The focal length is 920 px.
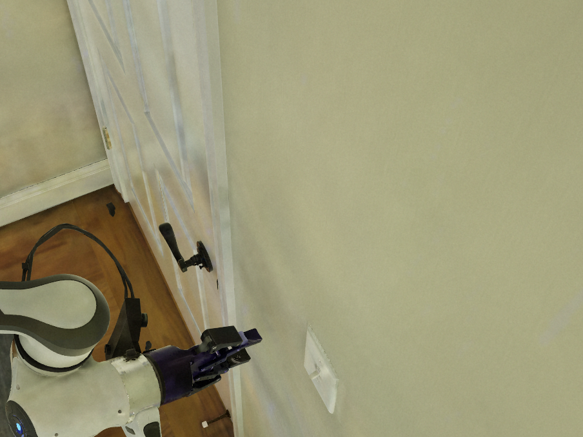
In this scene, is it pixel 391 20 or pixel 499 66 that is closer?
pixel 499 66

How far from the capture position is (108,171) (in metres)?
2.83

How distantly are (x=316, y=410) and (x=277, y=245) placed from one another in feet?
0.99

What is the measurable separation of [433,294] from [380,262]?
0.10 m

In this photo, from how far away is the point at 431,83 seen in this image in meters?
0.59

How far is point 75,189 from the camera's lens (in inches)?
111.68

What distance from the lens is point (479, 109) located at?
1.785 ft

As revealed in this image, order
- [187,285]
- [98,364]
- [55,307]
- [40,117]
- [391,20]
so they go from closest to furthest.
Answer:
[391,20]
[55,307]
[98,364]
[187,285]
[40,117]

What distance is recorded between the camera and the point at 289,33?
0.81 metres

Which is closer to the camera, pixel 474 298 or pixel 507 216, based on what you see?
pixel 507 216

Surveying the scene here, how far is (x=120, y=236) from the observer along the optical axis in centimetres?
281.5

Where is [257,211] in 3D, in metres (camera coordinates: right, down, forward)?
(-0.044, -0.010, 1.200)

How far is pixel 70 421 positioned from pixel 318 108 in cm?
55.3

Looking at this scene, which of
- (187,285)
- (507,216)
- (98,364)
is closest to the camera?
(507,216)

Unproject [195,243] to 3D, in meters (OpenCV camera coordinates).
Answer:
(-0.190, 0.049, 1.827)

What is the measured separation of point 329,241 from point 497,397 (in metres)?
0.30

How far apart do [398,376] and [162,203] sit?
4.196 feet

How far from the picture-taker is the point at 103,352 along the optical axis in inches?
103.29

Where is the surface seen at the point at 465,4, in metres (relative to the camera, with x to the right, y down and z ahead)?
(0.097, -0.120, 0.513)

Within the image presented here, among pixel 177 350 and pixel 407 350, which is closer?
pixel 407 350

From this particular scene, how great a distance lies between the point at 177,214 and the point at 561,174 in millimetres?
1502

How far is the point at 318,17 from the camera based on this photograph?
731mm

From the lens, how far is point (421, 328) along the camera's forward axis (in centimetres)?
78.6
